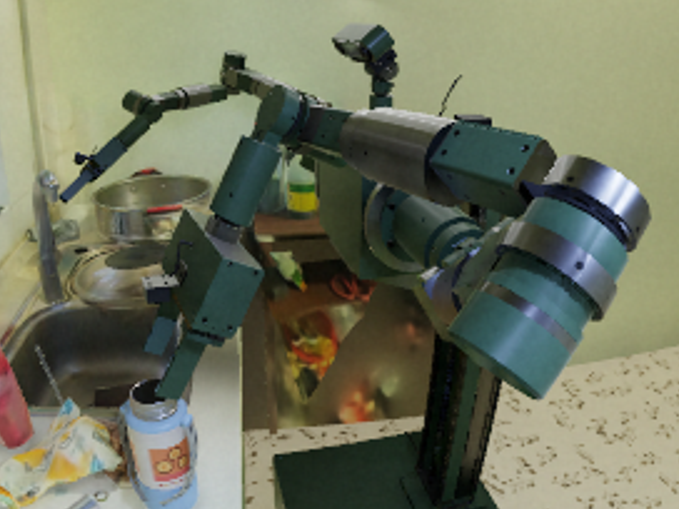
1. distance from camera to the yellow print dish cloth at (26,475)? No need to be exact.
65 centimetres
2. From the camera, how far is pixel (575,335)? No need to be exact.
27 centimetres
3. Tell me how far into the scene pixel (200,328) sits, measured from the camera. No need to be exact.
50 centimetres
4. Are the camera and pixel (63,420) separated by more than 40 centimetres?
Yes
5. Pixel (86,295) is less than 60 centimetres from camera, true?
No
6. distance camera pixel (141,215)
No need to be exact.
136 centimetres
